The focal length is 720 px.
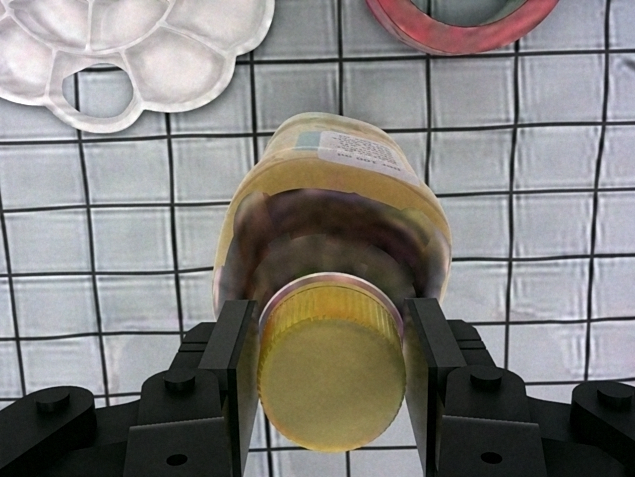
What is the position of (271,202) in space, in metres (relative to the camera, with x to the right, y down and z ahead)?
(-0.012, -0.009, 0.182)

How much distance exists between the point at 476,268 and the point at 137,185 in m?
0.20

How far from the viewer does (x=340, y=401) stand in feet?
0.47

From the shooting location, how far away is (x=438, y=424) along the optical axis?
0.400 feet

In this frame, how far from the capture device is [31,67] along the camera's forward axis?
0.39 metres

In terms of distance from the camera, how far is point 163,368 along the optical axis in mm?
434

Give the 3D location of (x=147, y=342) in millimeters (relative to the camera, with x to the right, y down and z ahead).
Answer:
(-101, 62, 431)

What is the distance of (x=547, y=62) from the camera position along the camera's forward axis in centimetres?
39.6

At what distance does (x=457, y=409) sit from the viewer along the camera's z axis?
0.10 metres

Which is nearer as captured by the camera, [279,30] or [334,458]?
[279,30]

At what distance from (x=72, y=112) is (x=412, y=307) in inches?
11.81

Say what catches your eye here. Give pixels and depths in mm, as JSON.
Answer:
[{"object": "red tape roll", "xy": [408, 20], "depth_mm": 352}]

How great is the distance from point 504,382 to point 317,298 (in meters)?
0.04

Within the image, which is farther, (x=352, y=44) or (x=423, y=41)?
(x=352, y=44)

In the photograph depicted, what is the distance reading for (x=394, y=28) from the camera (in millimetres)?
365

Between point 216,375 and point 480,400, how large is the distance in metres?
0.04

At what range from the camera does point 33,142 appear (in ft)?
1.31

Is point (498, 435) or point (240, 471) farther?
point (240, 471)
